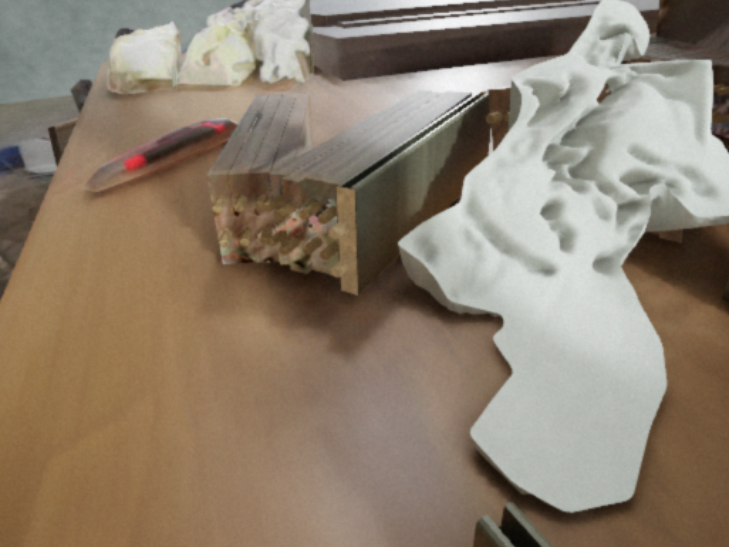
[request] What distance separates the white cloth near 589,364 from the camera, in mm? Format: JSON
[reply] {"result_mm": 241}
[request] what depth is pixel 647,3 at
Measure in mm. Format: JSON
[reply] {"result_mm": 933}
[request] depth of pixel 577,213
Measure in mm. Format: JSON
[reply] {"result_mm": 293}
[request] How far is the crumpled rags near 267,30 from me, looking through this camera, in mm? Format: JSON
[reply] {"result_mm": 743}
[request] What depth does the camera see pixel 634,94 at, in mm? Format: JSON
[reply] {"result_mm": 301}
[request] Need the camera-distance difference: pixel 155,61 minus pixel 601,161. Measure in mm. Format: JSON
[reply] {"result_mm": 445}
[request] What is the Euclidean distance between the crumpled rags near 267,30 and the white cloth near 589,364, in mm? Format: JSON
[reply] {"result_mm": 674}
